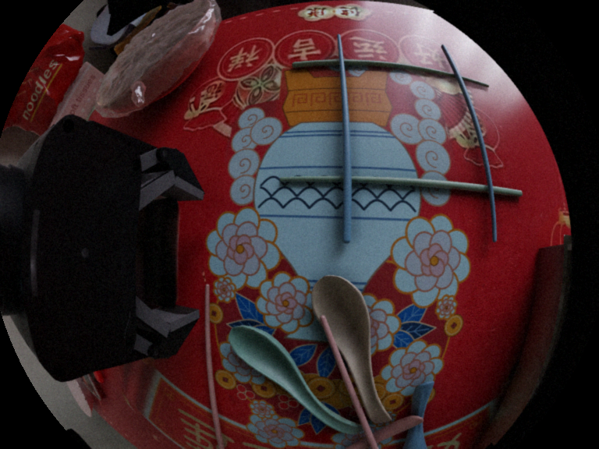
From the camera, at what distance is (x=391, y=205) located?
150mm

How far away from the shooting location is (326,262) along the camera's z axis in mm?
153

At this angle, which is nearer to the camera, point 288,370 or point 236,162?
point 288,370

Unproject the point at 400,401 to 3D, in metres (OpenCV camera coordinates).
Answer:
(0.086, 0.151, 0.124)

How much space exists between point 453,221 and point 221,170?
0.658 ft

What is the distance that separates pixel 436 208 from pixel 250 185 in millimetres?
151

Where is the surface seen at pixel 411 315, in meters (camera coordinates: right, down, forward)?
(0.084, 0.068, 0.136)

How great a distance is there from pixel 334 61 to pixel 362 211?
15.6cm

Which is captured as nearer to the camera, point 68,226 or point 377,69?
point 68,226

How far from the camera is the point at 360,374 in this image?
12.4 cm

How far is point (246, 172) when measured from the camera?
6.89 inches

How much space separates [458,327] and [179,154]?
0.777ft

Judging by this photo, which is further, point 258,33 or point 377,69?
point 258,33

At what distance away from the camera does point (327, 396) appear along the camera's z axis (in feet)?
0.449

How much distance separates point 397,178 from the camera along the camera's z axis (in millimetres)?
147

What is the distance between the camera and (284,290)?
0.156m

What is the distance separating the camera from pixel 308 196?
0.162 meters
